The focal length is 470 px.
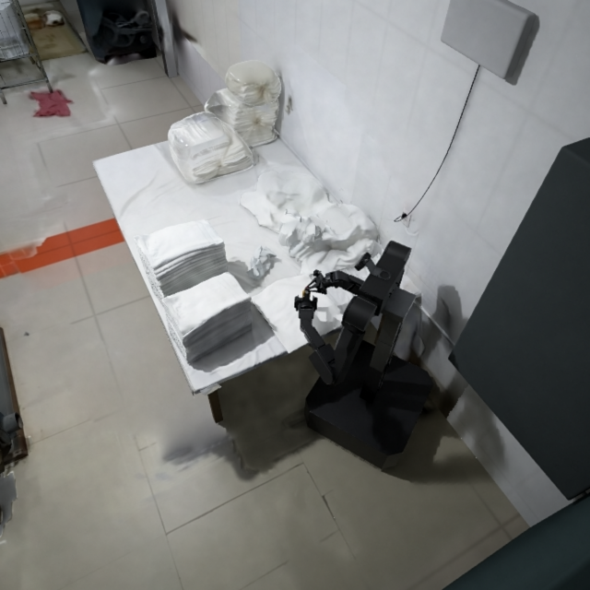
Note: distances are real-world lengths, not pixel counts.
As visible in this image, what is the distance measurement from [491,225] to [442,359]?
0.97 m

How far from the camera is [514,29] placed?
1.55 metres

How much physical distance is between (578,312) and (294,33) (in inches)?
93.14

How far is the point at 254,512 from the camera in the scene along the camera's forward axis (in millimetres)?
2528

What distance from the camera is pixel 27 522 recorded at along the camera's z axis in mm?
2460

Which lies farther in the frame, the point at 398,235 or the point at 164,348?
the point at 164,348

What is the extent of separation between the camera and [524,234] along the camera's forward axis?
162.3cm

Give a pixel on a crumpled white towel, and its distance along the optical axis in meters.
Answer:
(301,229), 2.679 meters

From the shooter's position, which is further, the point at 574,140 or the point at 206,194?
the point at 206,194

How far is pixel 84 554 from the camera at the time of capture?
2.37m

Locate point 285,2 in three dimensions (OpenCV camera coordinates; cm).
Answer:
(-6.0, -180.3, 287.6)

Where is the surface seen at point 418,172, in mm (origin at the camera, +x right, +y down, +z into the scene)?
(612, -608, 2323)

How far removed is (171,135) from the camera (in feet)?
10.13

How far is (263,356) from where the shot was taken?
2.35 meters

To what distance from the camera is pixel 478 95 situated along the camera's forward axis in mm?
1832

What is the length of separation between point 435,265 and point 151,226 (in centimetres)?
172.3

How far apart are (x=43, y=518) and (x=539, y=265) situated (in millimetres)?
2671

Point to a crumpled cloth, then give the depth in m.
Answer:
(264, 262), 2.680 m

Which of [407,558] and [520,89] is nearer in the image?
[520,89]
